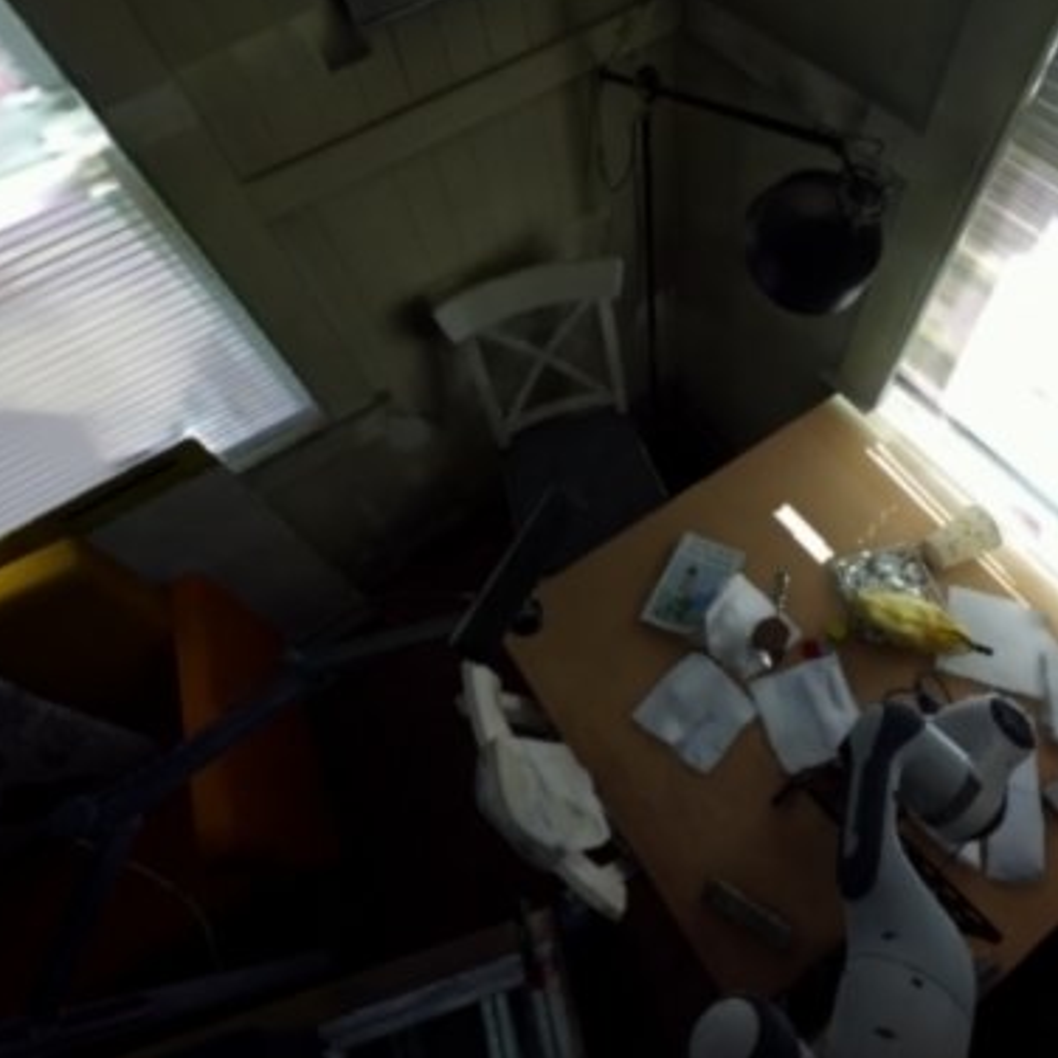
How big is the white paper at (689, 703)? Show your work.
True span ≈ 15.6 cm
Edges: (661, 680), (733, 740)
Span in pixels = √((733 - 661)² + (740 - 680)²) = 94 px
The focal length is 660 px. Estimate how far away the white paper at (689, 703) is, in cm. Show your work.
Depth = focal length · true span / span in pixels = 660 · 15.6 / 94 = 109.5 cm
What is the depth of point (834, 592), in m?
1.231
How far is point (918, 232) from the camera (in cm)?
109.1
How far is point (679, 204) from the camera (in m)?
1.675
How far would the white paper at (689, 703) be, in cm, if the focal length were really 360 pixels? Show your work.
Depth = focal length · true span / span in pixels = 360 · 15.6 / 94 = 59.7 cm
